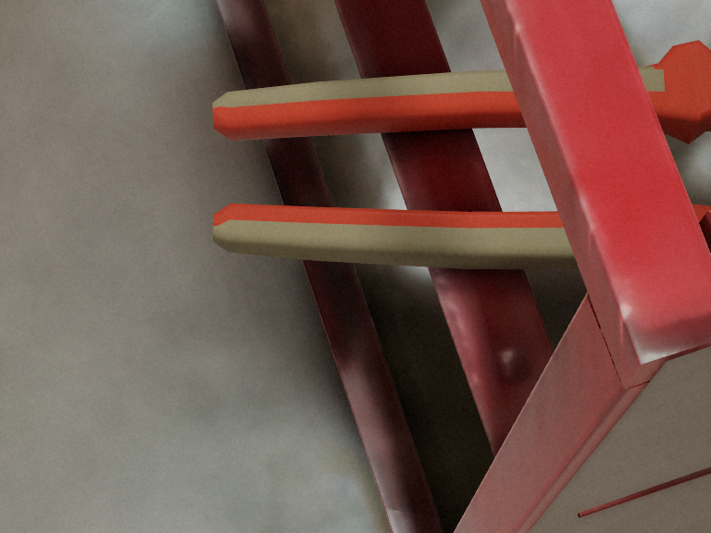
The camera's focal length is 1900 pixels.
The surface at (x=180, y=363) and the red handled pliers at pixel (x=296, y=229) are 394 millimetres apart.
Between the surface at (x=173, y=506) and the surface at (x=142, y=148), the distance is 198 millimetres.
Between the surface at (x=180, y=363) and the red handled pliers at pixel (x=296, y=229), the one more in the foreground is the red handled pliers at pixel (x=296, y=229).
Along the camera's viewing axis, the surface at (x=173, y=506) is 989 millimetres out.
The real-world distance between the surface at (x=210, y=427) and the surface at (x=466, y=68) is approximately 247 millimetres.
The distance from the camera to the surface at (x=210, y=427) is 1001 millimetres.
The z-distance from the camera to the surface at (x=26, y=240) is 1027 millimetres.
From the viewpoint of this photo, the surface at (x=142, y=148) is 1042 millimetres away.
